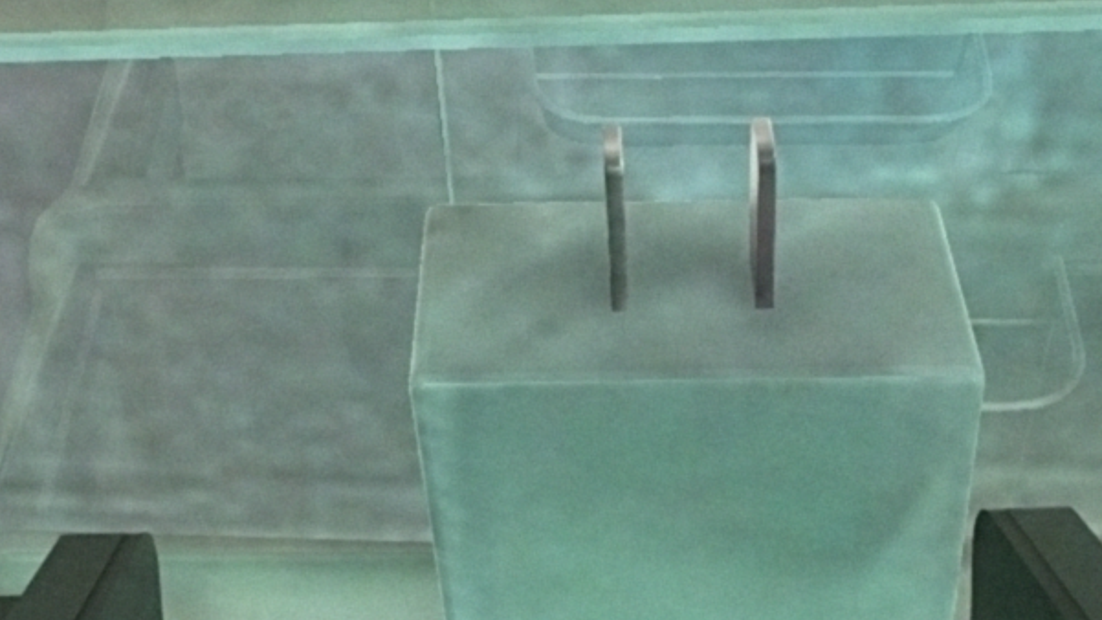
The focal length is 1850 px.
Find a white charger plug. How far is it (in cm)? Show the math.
Location: (791, 395)
Opposite edges: (416, 437), (976, 431)
Size in pixels = √((976 - 416)² + (437 - 431)²) = 560 px
Physical size ≈ 4.7 cm
Depth = focal length × physical size / size in pixels = 1850 × 4.7 / 560 = 15.5 cm
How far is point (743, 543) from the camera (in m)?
0.164
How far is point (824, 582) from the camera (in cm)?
16.7
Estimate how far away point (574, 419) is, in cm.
15.5
